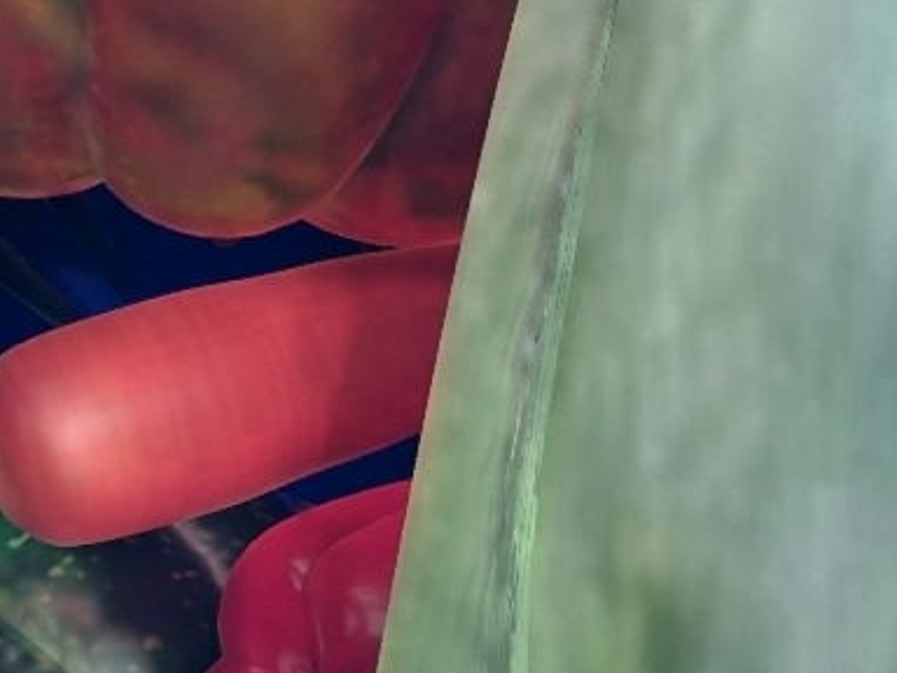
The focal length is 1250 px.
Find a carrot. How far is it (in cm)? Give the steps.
Location: (262, 356)
Edge pixels: (199, 287), (258, 494)
Size in the image = sqrt((258 - 199)^2 + (494 - 287)^2) = 215 px
Actual size: about 3.5 cm
Depth = focal length * actual size / size in the image = 1250 * 3.5 / 215 = 20.3 cm
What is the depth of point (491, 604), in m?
0.095
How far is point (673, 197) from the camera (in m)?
0.093
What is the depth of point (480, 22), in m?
0.169
